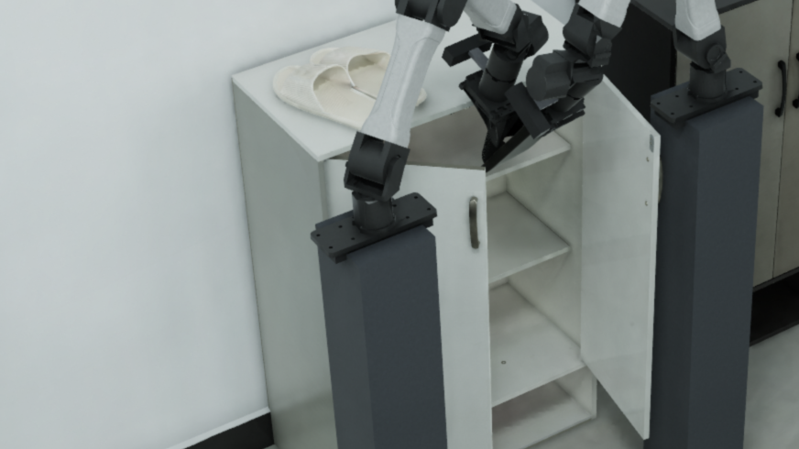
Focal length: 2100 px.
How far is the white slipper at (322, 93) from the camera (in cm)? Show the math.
Actual size ≈ 9.8 cm
Edges: (315, 114), (333, 64)
Size in pixels = √((333 - 315)² + (114 - 64)²) = 53 px
Distance from the camera = focal length · actual size / size in pixels = 2100 · 9.8 / 53 = 388.3 cm
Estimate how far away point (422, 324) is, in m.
3.436
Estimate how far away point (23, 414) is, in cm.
393.2
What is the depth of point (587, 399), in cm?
437.1
